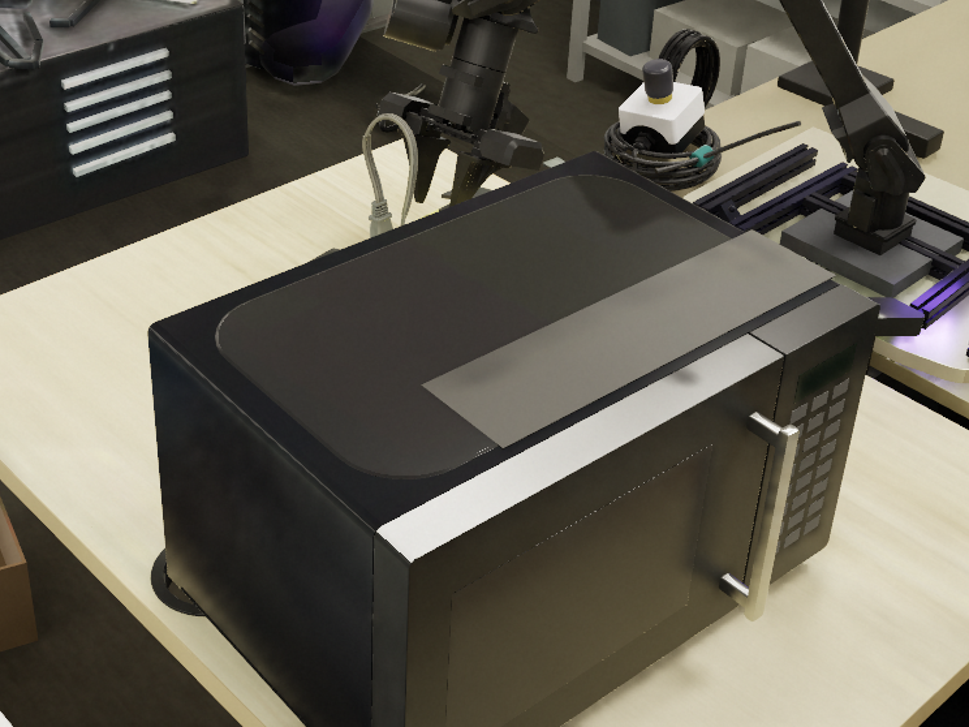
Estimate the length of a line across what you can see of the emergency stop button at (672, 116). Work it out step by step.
True size ~ 9.3 cm
Opposite edges: (632, 93), (699, 132)
Size in the image = sqrt((699 - 632)**2 + (132 - 93)**2) = 78 px
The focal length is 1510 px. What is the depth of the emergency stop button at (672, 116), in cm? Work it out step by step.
Depth = focal length * true size / size in the image = 1510 * 9.3 / 78 = 180.0 cm
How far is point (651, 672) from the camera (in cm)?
112.1
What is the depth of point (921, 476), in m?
1.325
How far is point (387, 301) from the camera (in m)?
1.073
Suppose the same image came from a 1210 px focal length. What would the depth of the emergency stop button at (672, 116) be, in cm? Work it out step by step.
Depth = focal length * true size / size in the image = 1210 * 9.3 / 78 = 144.3 cm
